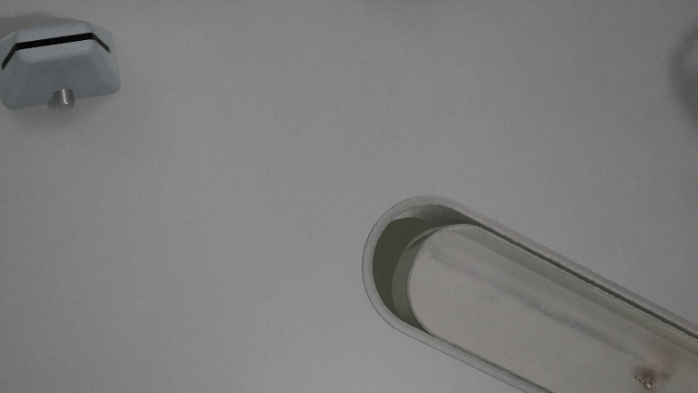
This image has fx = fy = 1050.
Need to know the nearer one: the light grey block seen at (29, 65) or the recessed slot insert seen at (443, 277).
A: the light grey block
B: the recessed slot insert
A: the light grey block
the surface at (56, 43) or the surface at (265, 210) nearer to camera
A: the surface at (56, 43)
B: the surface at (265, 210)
A: the surface at (56, 43)
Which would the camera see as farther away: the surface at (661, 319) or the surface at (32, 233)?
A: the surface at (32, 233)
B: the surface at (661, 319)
B: the surface at (661, 319)
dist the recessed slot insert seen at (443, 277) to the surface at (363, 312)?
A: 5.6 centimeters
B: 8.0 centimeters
A: 5.6 centimeters
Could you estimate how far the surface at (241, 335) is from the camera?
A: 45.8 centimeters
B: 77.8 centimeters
A: 45.8 centimeters
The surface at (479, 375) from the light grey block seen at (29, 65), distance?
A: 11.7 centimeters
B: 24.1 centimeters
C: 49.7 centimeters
B: 24.1 centimeters
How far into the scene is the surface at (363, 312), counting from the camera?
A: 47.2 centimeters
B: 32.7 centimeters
A: 47.2 centimeters
